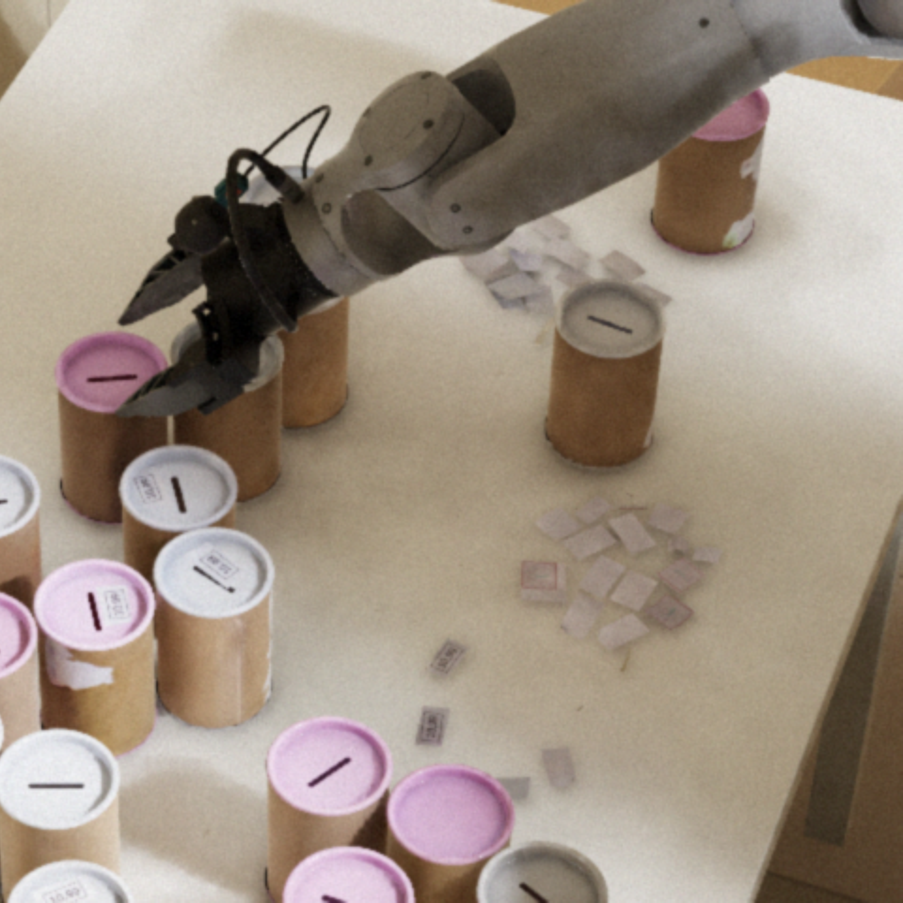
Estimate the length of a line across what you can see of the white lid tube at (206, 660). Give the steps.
Actual size ≈ 6.8 cm
Endpoints: (158, 660), (270, 660)
Size in the image = 270 - 158 = 112 px
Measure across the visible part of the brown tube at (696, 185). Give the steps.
Actual size ≈ 6.9 cm
Endpoints: (656, 181), (756, 193)
Size in the image = sqrt((756 - 656)^2 + (193 - 181)^2) = 101 px
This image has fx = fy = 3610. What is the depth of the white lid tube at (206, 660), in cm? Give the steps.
Depth = focal length * actual size / size in the image = 3610 * 6.8 / 112 = 219.2 cm
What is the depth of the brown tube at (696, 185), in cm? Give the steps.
Depth = focal length * actual size / size in the image = 3610 * 6.9 / 101 = 246.6 cm
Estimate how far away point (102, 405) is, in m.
2.276
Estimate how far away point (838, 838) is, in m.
3.100
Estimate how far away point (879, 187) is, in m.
2.563
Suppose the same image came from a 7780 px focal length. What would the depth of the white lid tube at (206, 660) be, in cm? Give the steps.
Depth = focal length * actual size / size in the image = 7780 * 6.8 / 112 = 472.4 cm
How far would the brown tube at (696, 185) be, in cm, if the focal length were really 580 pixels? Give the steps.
Depth = focal length * actual size / size in the image = 580 * 6.9 / 101 = 39.6 cm
